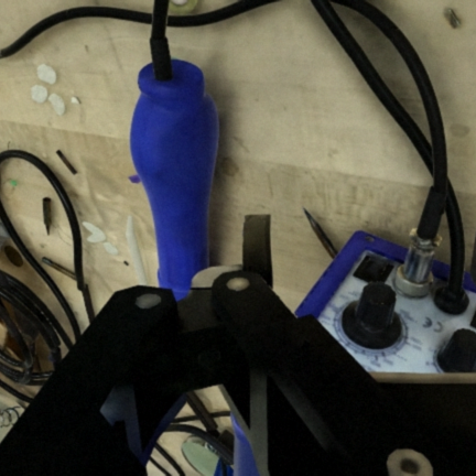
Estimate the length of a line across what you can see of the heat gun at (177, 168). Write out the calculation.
Actual size ≈ 4.5 cm
Endpoints: (134, 166), (213, 171)
Size in the image = √((213 - 134)² + (171 - 166)²) = 79 px
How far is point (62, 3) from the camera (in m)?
0.332
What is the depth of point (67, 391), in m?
0.089
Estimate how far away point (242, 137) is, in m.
0.317
